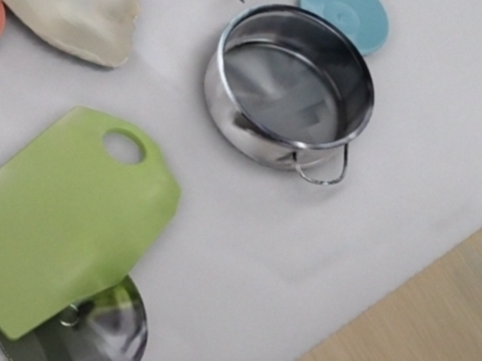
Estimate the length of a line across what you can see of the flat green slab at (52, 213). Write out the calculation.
Real size ≈ 8.5 cm
Edge pixels: (6, 162), (118, 284)
Size in pixels = sqrt((118 - 6)^2 + (284 - 162)^2) = 166 px
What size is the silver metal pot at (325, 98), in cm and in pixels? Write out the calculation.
Real size ≈ 9.6 cm
Edge pixels: (212, 56), (369, 121)
Size in pixels = sqrt((369 - 212)^2 + (121 - 56)^2) = 170 px
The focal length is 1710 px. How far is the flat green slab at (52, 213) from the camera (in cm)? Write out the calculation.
Distance = focal length * real size / size in pixels = 1710 * 8.5 / 166 = 87.6 cm
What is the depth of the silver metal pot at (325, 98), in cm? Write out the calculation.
Distance = focal length * real size / size in pixels = 1710 * 9.6 / 170 = 96.6 cm
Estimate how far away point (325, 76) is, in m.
1.006
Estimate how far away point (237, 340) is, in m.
0.881
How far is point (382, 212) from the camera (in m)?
0.969
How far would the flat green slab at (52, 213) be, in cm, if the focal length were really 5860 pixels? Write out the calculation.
Distance = focal length * real size / size in pixels = 5860 * 8.5 / 166 = 300.1 cm
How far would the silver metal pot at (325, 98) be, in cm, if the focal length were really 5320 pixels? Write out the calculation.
Distance = focal length * real size / size in pixels = 5320 * 9.6 / 170 = 300.4 cm
